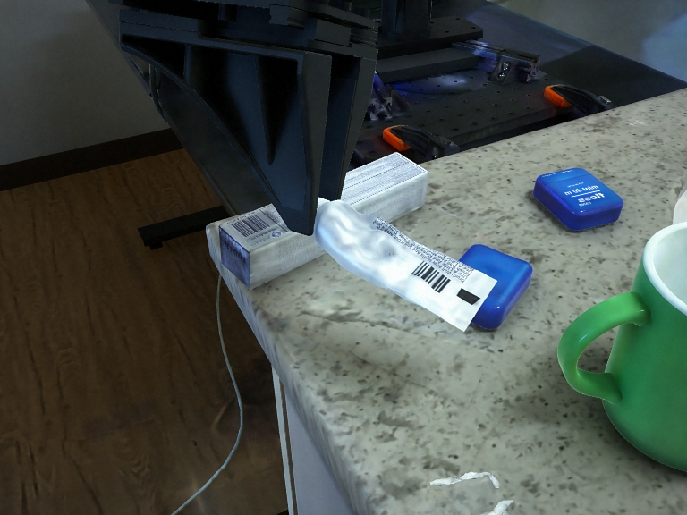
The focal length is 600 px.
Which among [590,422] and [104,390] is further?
[104,390]

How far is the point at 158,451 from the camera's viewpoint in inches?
49.18

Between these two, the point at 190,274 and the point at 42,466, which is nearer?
the point at 42,466

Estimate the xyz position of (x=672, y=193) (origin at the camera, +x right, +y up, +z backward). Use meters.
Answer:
(0.239, 0.046, -0.439)

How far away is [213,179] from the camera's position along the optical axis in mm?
597

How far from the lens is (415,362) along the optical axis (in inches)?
12.42

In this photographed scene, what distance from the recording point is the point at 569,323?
0.337 m

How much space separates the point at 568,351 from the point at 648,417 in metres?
0.047

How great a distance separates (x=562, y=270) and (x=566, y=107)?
15.42 inches

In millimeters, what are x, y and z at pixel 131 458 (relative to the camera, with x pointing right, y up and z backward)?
(-436, -412, -1238)

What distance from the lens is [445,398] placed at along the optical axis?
297 mm

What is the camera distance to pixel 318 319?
341 millimetres

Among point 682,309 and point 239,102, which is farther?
point 239,102

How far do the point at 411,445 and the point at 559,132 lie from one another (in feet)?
1.121

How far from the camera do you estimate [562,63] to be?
82.0 cm

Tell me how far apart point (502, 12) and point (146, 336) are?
1.090 m

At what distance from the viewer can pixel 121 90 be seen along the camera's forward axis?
203.7 centimetres

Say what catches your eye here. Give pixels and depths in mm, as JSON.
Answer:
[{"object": "small white scraps", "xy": [477, 495], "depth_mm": 256}, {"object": "blue floss box", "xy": [572, 209], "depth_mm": 395}, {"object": "white squeezed tube", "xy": [427, 282], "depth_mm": 256}]
